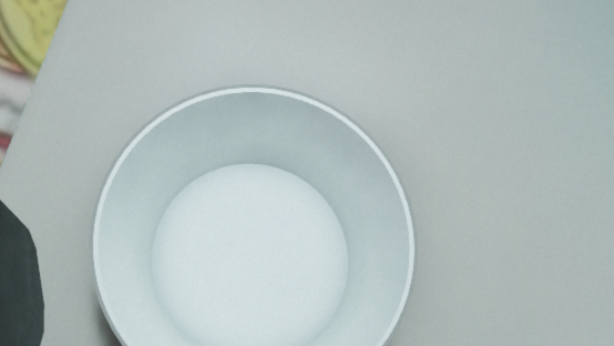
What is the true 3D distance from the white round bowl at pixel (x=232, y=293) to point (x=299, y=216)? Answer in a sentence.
Measured point to point, the white round bowl at pixel (x=232, y=293) and point (x=299, y=216) are 4.4 centimetres apart.
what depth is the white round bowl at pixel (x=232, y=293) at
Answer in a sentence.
From where the picture was taken, the white round bowl at pixel (x=232, y=293) is about 42.6 centimetres away.
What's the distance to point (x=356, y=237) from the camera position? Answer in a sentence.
Looking through the camera, point (x=356, y=237) is about 42.8 centimetres away.
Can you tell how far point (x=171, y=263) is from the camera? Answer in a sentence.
The depth of point (x=171, y=263) is 42.6 centimetres.
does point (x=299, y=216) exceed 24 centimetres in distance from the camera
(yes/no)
yes
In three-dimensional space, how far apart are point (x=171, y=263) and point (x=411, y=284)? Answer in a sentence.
distance from point (x=171, y=263) to point (x=411, y=284) is roughly 10.7 centimetres
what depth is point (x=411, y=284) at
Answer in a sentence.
From where the picture was taken, point (x=411, y=284) is about 38.0 centimetres away.
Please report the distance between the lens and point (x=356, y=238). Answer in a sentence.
From the lens, point (x=356, y=238) is about 42.8 centimetres away.
